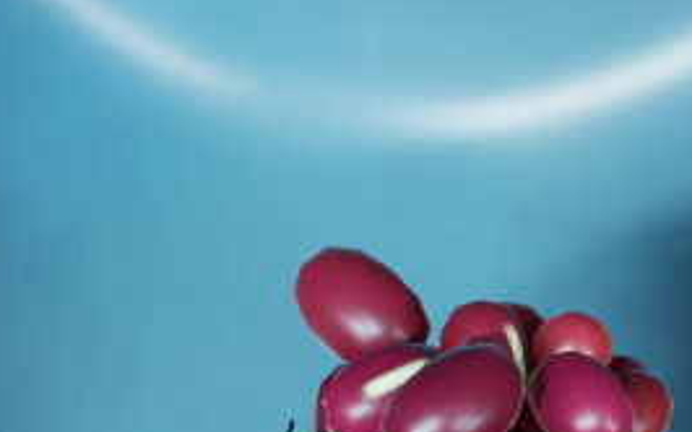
The distance from the camera to pixel (x=14, y=300) is 0.17 m.
The distance from the camera to pixel (x=159, y=324) is 0.18 m.
The range from the camera to pixel (x=680, y=27) is 0.19 m.
The photo places pixel (x=188, y=92) at a depth of 0.19 m.
The range from the camera to pixel (x=446, y=123) is 0.20 m.
Pixel (x=84, y=58) has a depth from the camera of 0.18 m.
